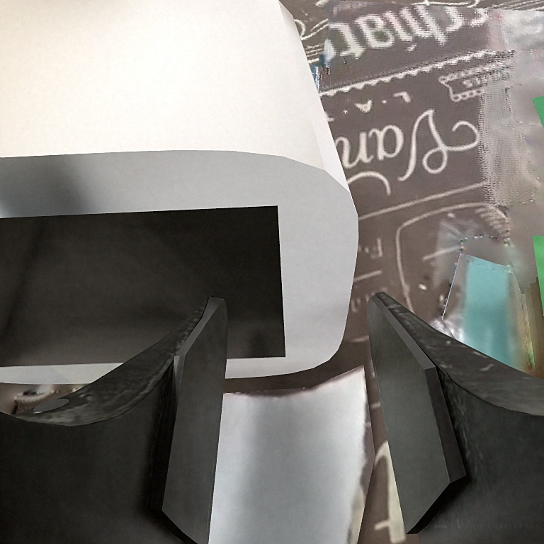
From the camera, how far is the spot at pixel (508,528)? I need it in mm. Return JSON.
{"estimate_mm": 63}

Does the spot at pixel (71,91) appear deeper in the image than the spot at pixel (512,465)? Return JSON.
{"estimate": true}

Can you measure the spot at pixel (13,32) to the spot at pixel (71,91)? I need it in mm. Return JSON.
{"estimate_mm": 45}

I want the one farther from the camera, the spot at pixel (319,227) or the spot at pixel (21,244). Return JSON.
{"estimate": "spot at pixel (21,244)"}

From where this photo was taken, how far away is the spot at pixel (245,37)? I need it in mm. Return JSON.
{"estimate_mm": 127}

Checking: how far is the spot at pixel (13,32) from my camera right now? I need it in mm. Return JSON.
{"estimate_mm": 133}

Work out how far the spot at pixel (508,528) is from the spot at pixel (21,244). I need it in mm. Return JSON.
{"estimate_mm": 193}

